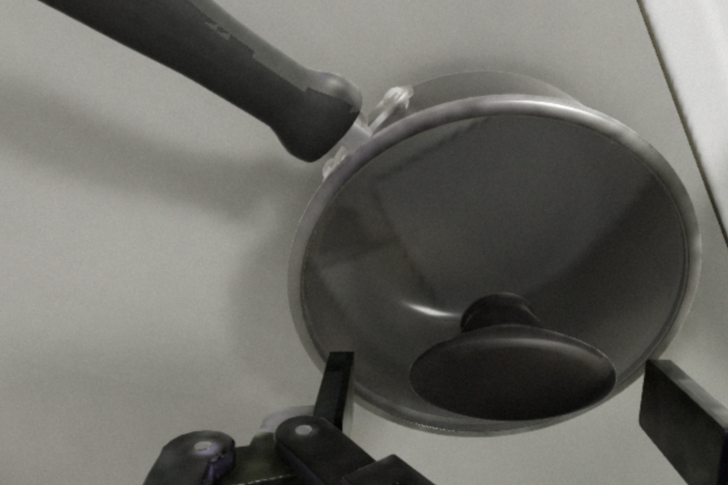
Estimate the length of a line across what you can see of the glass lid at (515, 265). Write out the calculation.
Actual span: about 15.1 cm
Edge pixels: (287, 265), (701, 265)
Span in pixels = 701 - 287 = 414 px
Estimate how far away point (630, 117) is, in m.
0.243
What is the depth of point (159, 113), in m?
0.239
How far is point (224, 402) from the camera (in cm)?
32.9
